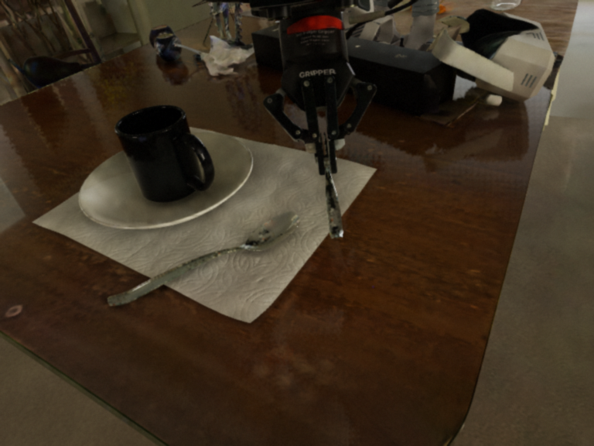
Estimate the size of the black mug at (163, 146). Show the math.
True size ~ 12.3 cm
Endpoints: (147, 106), (185, 197)
Size in pixels = sqrt((185 - 147)**2 + (197 - 106)**2) = 99 px
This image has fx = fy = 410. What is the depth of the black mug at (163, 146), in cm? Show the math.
Distance = focal length * true size / size in pixels = 410 * 12.3 / 99 = 50.9 cm
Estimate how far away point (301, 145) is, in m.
0.61
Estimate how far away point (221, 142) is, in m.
0.59
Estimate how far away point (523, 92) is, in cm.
60.7
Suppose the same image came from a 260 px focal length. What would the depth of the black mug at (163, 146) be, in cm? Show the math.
Distance = focal length * true size / size in pixels = 260 * 12.3 / 99 = 32.3 cm
